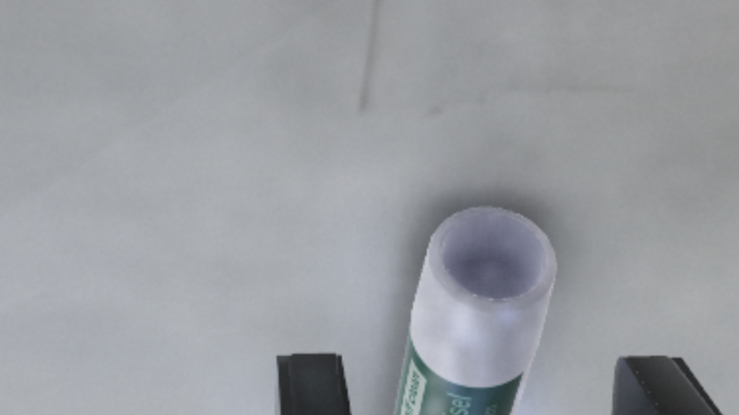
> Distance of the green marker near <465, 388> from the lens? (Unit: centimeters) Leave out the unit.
18.3
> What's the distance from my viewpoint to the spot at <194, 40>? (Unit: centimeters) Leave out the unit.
15.4
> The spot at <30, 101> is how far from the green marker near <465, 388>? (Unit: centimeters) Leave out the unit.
6.4
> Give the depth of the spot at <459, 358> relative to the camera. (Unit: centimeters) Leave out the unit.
17.8
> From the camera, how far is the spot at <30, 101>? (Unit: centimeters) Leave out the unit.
16.1
